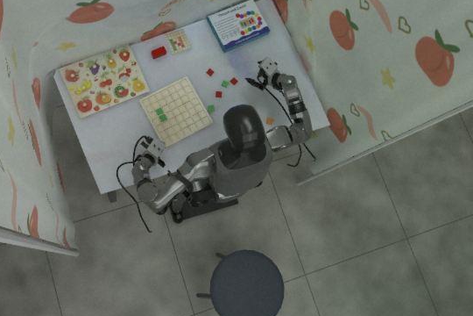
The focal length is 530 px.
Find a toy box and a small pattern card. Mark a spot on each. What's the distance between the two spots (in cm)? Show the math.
Toy box: at (240, 32), depth ≈ 217.4 cm
Small pattern card: at (178, 45), depth ≈ 216.1 cm
Difference in the image plane ≈ 25.9 cm
Depth difference = 217.4 − 216.1 = 1.3 cm
Distance = √(difference in the image plane² + depth difference²) = √(25.9² + 1.3²) = 25.9 cm
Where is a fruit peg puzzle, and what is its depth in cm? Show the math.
Pixel: (69, 85)
Opposite edges: (70, 93), (139, 66)
Apparent size = √((139 − 70)² + (93 − 66)²) = 74 px
Physical size ≈ 28.9 cm
Depth = focal length × physical size / apparent size = 530 × 28.9 / 74 = 207.0 cm
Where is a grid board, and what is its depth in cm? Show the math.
Pixel: (184, 102)
Opposite edges: (163, 87), (188, 135)
Apparent size = √((188 − 163)² + (135 − 87)²) = 54 px
Physical size ≈ 21.6 cm
Depth = focal length × physical size / apparent size = 530 × 21.6 / 54 = 212.0 cm
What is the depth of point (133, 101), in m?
2.077
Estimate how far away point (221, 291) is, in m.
2.206
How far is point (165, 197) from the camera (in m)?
1.698
